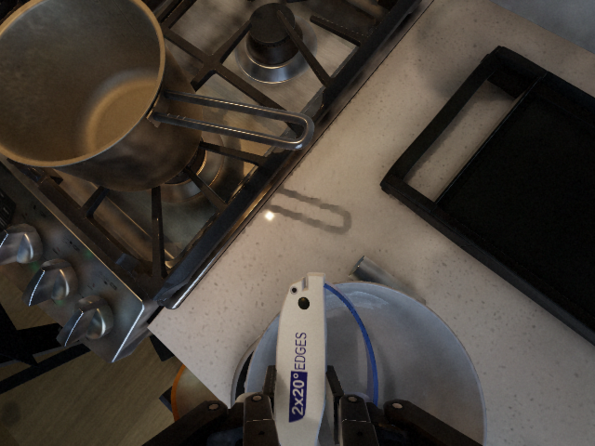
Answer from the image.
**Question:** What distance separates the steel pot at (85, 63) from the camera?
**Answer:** approx. 11.1 inches

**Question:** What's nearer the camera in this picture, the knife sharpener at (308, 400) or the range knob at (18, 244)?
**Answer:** the knife sharpener

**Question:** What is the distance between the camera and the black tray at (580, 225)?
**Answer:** approx. 11.7 inches

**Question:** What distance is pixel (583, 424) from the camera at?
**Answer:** approx. 11.0 inches

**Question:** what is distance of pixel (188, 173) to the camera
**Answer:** approx. 11.8 inches

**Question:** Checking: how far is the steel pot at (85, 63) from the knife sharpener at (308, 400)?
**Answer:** approx. 15.6 inches

